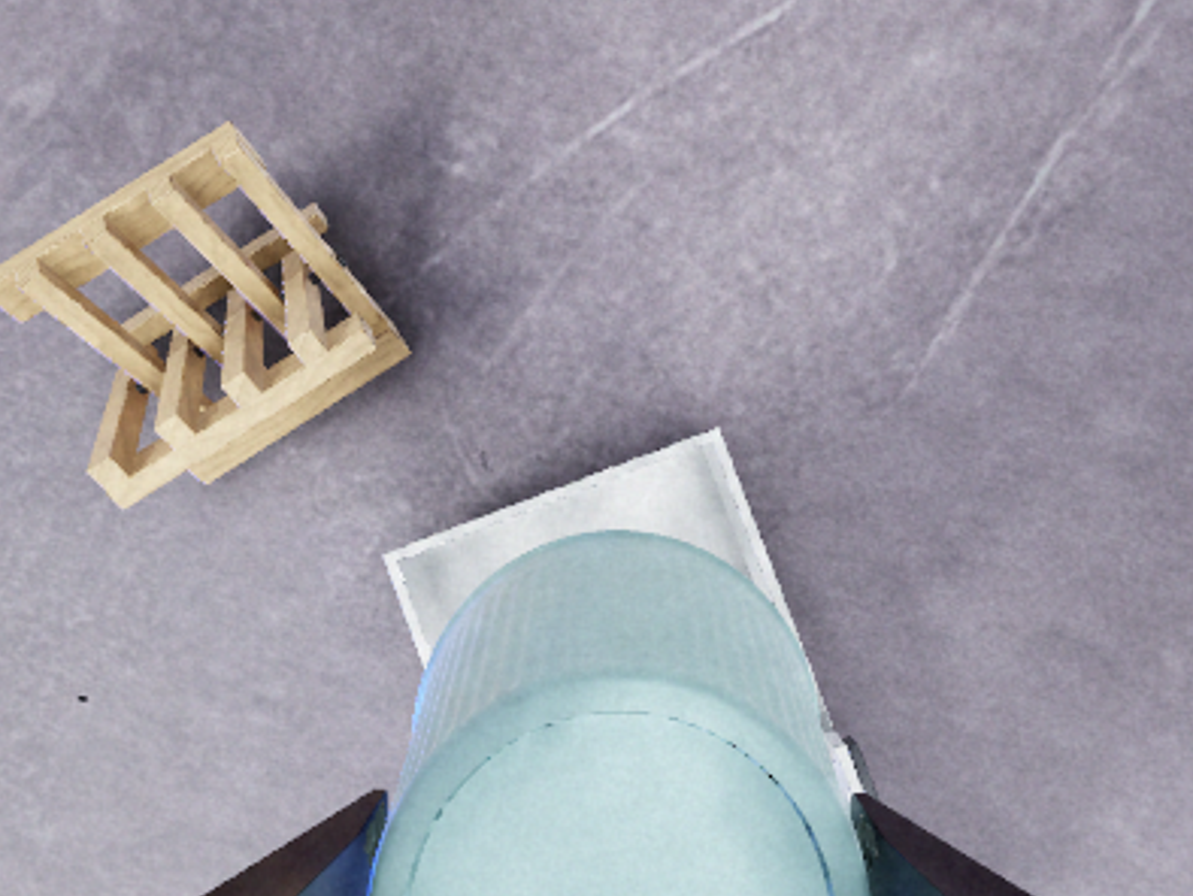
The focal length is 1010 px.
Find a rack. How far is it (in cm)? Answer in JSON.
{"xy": [252, 298], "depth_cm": 29.2}
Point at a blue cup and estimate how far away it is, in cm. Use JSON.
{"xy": [631, 767], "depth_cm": 11.0}
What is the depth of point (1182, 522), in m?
0.34
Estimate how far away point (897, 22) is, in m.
0.34
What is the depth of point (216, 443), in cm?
26.3
